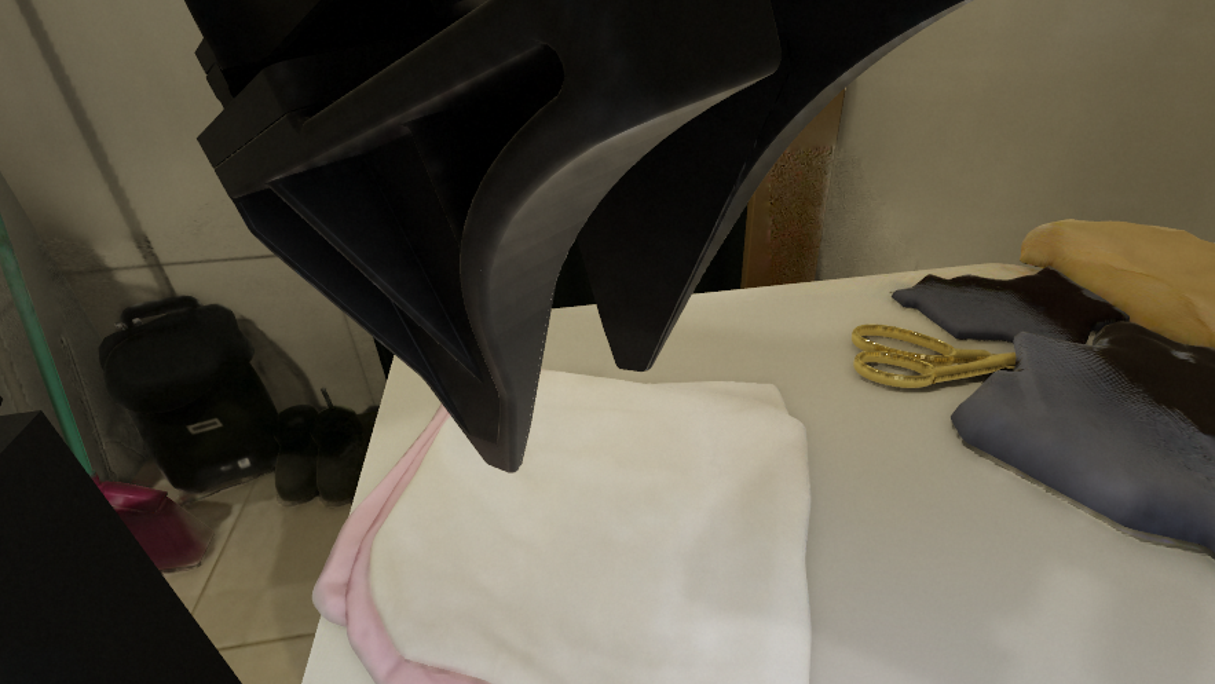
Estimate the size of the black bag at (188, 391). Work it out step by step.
Actual size ≈ 40.6 cm
Opposite edges: (154, 300), (222, 482)
Size in the image = √((222 - 154)² + (482 - 300)²) = 194 px
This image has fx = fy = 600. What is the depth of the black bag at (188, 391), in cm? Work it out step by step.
Distance = focal length × actual size / size in the image = 600 × 40.6 / 194 = 125.6 cm
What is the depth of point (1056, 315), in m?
0.408
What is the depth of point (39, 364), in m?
0.987
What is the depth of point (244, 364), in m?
1.263
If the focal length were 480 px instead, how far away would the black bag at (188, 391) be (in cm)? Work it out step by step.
Distance = focal length × actual size / size in the image = 480 × 40.6 / 194 = 100.5 cm
